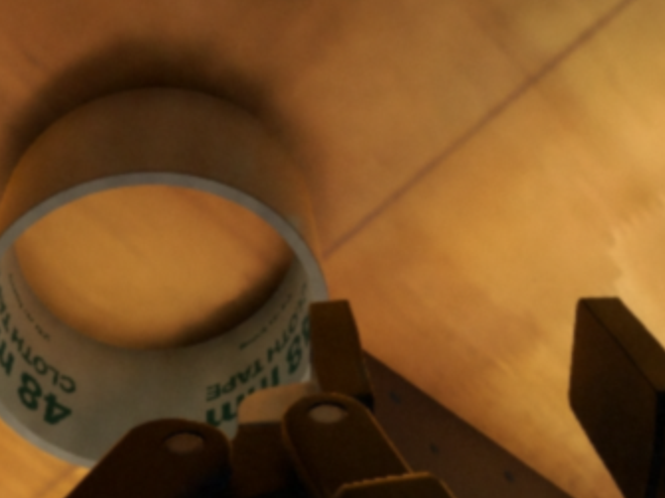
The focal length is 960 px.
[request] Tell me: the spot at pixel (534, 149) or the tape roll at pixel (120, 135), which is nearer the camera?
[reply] The tape roll at pixel (120, 135)
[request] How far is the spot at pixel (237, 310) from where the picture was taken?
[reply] 0.279 m
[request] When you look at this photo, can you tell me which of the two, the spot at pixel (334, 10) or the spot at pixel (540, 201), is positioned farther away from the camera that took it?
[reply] The spot at pixel (540, 201)
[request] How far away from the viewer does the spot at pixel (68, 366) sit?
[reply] 0.260 m
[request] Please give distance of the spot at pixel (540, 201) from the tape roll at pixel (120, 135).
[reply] 0.122 m
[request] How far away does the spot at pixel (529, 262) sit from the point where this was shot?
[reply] 0.283 m
